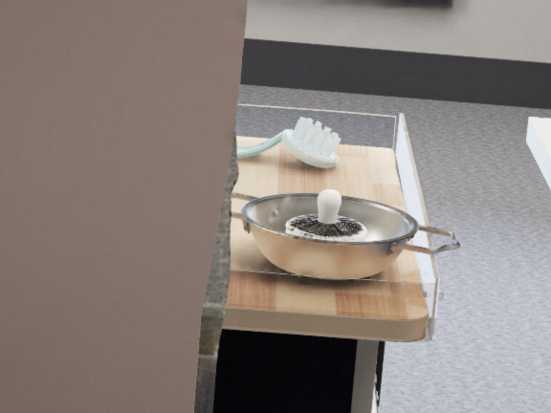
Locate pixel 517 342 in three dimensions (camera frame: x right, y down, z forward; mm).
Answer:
(344, 193, 3073)

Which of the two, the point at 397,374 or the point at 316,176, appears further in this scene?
the point at 397,374

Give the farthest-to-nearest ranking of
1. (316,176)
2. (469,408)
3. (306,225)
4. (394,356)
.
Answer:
1. (394,356)
2. (469,408)
3. (316,176)
4. (306,225)

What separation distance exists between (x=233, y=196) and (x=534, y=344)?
189.0 cm

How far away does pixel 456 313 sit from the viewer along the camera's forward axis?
10.457 ft

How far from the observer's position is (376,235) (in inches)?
48.35

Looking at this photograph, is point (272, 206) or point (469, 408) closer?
point (272, 206)

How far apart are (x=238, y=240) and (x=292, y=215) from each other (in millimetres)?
35

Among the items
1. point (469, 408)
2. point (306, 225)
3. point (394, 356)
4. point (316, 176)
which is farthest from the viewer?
point (394, 356)

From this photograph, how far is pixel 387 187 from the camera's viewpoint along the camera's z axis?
139.5 cm

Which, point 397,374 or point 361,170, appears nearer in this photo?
point 361,170

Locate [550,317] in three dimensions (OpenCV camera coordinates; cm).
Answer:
(40.6, 16.5, 320.2)

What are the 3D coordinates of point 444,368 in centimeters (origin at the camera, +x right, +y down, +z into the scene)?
(22.9, 22.0, 293.6)

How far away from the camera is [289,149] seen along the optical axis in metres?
1.423

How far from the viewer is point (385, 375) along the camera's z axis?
2.889 m

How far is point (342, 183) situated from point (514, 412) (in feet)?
4.728

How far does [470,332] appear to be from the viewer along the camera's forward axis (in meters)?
3.102

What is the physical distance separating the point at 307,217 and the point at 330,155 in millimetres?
230

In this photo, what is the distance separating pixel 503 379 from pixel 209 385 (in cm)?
184.2

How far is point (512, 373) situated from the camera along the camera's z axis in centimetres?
293.9

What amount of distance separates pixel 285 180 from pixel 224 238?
0.308m

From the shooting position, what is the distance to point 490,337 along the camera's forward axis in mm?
3084

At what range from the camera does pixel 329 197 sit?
3.910ft
